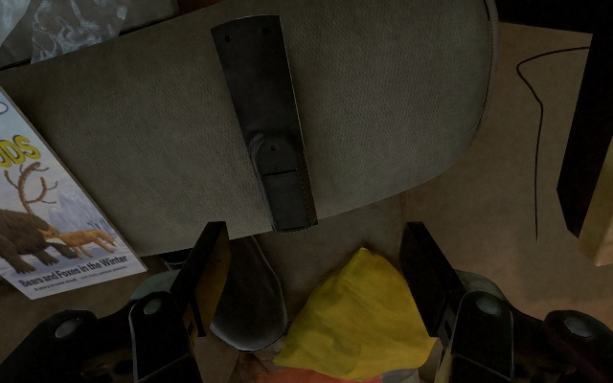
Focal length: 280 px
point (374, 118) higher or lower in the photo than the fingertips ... higher
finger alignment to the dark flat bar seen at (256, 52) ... 39 mm to the left and 65 mm up
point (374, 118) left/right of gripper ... right
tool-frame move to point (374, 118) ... 56 mm to the right, 12 mm up and 145 mm forward
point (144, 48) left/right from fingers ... 145 mm to the left
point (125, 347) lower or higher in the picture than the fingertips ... lower
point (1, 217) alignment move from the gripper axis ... 303 mm to the left and 82 mm down
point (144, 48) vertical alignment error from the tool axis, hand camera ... 66 mm up
